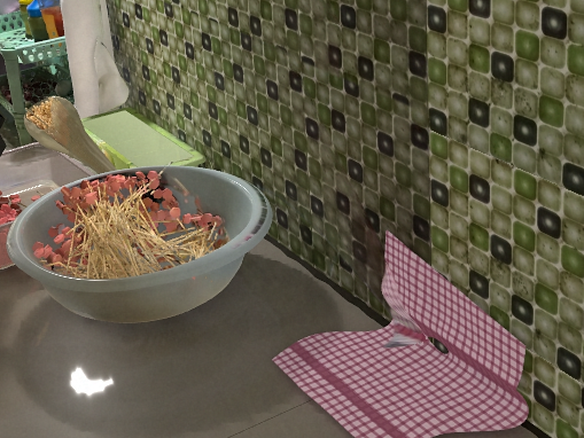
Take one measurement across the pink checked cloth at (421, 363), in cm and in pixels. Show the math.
Real span ≈ 19.3 cm
Endpoints: (355, 437), (475, 304)
Span in pixels = √((475 - 355)² + (437 - 304)²) = 179 px
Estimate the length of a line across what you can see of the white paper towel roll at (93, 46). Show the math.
Real span ≈ 8.5 cm
Endpoints: (66, 50), (112, 44)
Span in pixels = √((112 - 66)² + (50 - 44)²) = 46 px
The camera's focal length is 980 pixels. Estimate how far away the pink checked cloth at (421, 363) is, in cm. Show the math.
Distance from the camera = focal length · real span / span in pixels = 980 · 19.3 / 179 = 105.7 cm
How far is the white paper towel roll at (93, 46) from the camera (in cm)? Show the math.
Distance from the camera = focal length · real span / span in pixels = 980 · 8.5 / 46 = 181.1 cm
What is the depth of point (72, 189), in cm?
143.3
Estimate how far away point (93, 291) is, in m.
1.196
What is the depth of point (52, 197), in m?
1.442
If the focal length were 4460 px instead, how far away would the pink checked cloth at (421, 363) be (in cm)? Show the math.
Distance from the camera = focal length · real span / span in pixels = 4460 · 19.3 / 179 = 480.9 cm
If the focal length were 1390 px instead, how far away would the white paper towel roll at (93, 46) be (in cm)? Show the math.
Distance from the camera = focal length · real span / span in pixels = 1390 · 8.5 / 46 = 256.8 cm
